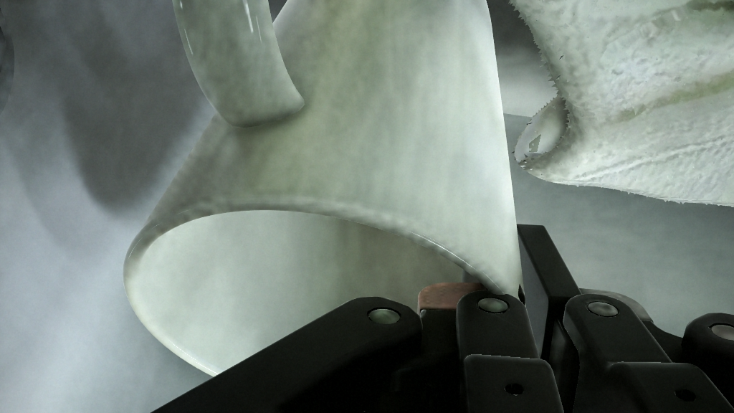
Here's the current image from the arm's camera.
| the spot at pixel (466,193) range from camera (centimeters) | 13.5 |
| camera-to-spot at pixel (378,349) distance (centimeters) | 11.3 |
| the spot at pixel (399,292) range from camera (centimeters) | 19.9 |
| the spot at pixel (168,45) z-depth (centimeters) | 20.9 |
